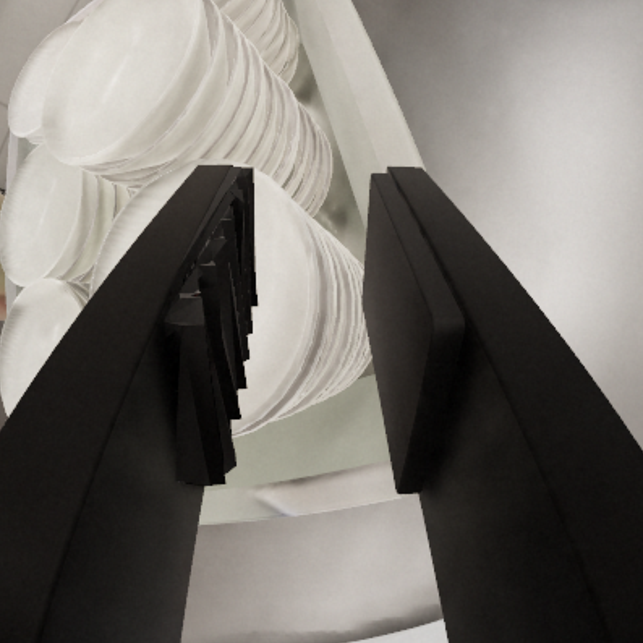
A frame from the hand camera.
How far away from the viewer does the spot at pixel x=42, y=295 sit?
I'd say 18.1 cm.
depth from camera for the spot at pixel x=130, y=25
Depth: 14.1 cm.
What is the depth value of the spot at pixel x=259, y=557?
The depth is 27.1 cm.
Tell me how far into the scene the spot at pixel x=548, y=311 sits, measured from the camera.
About 22.1 cm from the camera.
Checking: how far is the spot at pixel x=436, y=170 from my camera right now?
Looks like 24.7 cm.
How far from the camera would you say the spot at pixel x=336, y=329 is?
Looks like 12.9 cm.
